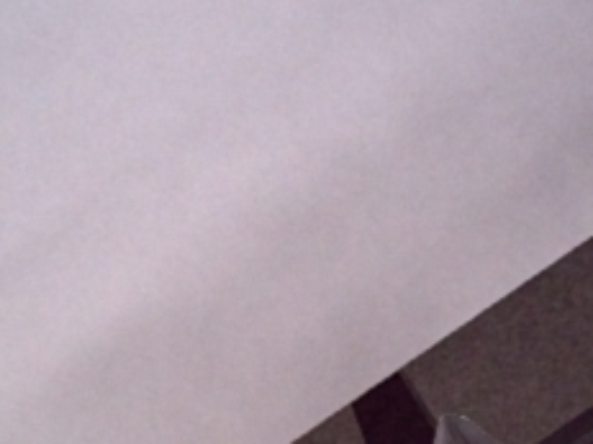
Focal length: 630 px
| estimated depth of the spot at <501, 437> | 967 mm |
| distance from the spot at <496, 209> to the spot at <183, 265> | 132 mm |
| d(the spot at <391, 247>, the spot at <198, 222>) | 81 mm |
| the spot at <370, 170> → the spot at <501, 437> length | 835 mm |
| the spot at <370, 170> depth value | 260 mm |
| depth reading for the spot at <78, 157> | 247 mm |
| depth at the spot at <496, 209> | 267 mm |
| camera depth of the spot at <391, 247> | 266 mm |
